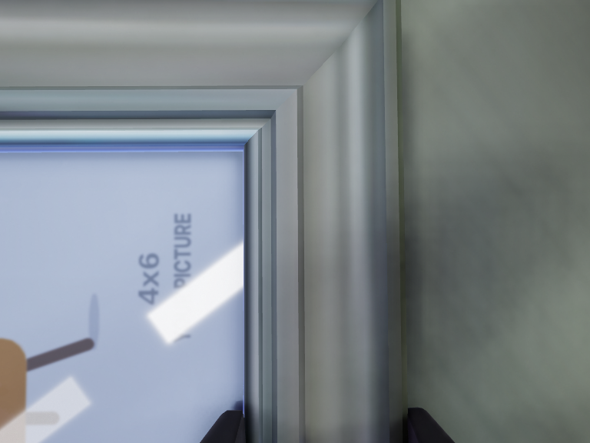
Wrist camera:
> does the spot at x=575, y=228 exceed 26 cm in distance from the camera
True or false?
false
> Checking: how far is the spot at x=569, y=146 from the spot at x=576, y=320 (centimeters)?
About 3.7 cm.
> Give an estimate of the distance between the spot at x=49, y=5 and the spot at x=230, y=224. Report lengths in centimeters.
They're about 4.6 cm apart.
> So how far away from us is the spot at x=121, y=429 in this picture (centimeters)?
11.1 cm from the camera.
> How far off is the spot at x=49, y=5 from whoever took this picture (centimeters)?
Estimated at 10.6 cm.
